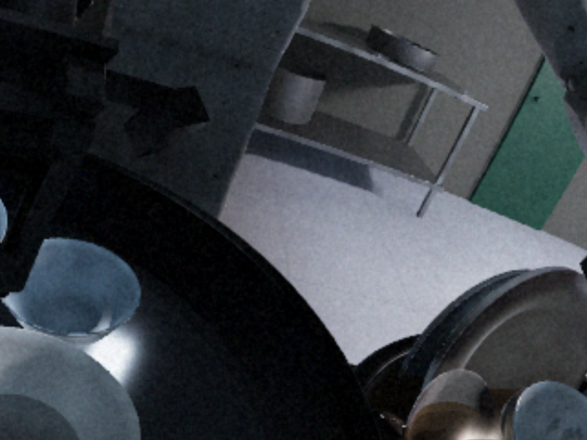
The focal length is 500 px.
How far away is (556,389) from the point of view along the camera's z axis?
471mm

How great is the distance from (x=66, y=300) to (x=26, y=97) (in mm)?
244

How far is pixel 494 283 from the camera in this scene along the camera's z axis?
0.438 metres

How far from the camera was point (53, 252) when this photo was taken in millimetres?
374

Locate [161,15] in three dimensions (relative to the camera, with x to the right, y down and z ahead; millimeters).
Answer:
(-127, -206, 459)

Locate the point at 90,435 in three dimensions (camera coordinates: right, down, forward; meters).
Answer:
(-0.122, 0.131, 0.266)

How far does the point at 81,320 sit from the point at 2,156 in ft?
0.670

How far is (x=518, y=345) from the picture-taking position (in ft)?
1.526

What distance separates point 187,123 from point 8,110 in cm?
9.8

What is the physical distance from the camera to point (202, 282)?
1.333ft

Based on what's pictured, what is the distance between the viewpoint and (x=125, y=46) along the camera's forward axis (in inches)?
19.31

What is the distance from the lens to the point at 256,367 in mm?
367

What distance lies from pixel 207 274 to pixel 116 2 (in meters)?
0.287

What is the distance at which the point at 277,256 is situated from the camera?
2.119 metres
